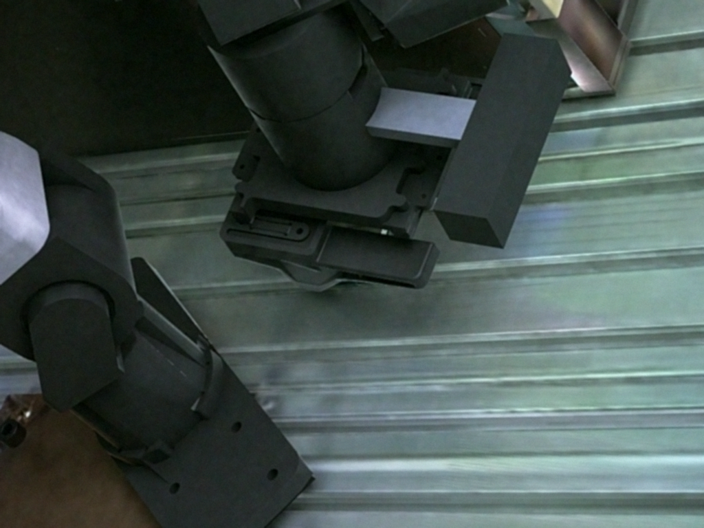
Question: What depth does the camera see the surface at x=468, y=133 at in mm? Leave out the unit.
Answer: 1025

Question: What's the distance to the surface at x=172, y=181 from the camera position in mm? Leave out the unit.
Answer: 1289

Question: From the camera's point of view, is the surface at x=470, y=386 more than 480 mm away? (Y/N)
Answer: Y

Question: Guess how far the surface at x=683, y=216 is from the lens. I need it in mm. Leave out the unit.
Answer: 1068

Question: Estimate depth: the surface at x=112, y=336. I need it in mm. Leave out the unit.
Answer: 1066

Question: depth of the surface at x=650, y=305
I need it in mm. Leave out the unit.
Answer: 1050

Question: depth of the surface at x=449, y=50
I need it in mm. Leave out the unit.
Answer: 1144

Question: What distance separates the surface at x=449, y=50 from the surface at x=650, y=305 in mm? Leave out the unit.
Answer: 172

